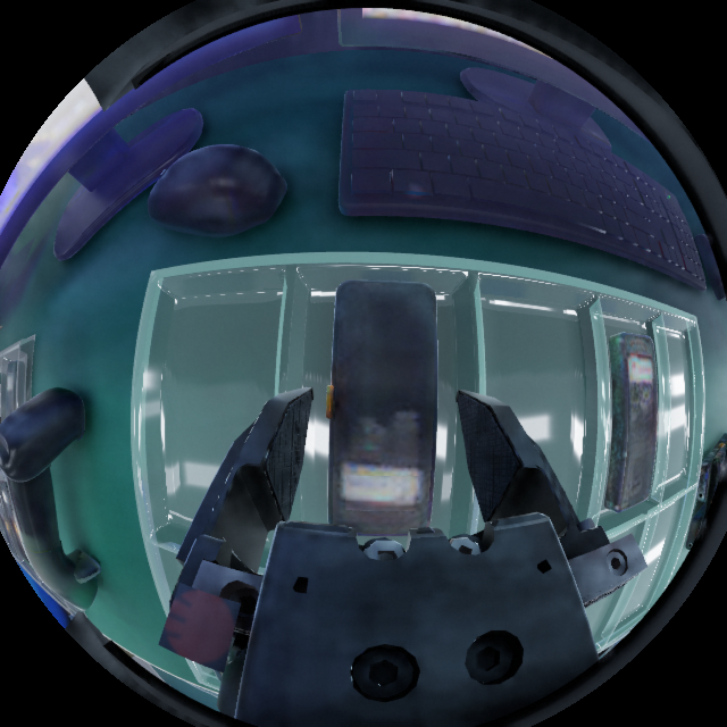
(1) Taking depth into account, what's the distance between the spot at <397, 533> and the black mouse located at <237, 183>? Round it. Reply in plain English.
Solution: Between the spot at <397, 533> and the black mouse located at <237, 183>, the distance is 8 inches.
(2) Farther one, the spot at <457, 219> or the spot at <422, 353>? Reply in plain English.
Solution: Between the spot at <457, 219> and the spot at <422, 353>, the greater distance from the camera belongs to the spot at <457, 219>.
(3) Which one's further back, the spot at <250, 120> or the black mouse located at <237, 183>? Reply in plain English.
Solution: Measured from the camera, the farther of the spot at <250, 120> and the black mouse located at <237, 183> is the spot at <250, 120>.
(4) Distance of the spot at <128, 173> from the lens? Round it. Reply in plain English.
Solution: The spot at <128, 173> sits 6 inches from the camera.
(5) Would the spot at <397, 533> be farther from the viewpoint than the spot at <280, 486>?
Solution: Yes
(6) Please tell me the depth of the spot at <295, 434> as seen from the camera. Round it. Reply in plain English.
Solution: The depth of the spot at <295, 434> is 3 inches.
